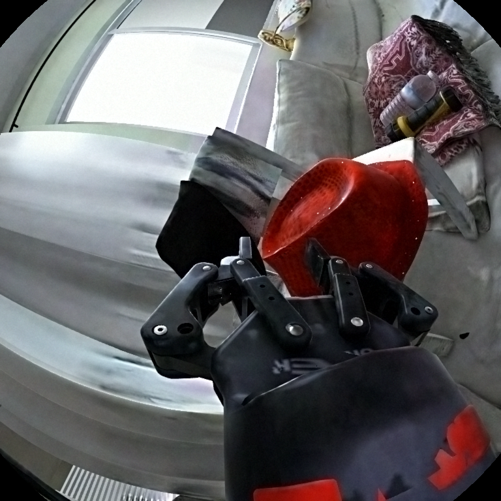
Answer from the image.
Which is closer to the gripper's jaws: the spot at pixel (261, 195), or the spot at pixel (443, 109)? the spot at pixel (261, 195)
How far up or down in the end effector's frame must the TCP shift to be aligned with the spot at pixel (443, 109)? 204 millimetres up
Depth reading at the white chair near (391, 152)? ~233 millimetres
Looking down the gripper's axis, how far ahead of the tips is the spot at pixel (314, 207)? ~78 millimetres
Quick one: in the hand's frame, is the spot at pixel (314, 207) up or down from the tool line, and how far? 11 millimetres up
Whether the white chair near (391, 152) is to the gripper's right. yep
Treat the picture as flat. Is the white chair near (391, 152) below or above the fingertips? above
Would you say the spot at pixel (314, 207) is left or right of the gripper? right
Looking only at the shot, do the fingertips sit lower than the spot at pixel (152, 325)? nope
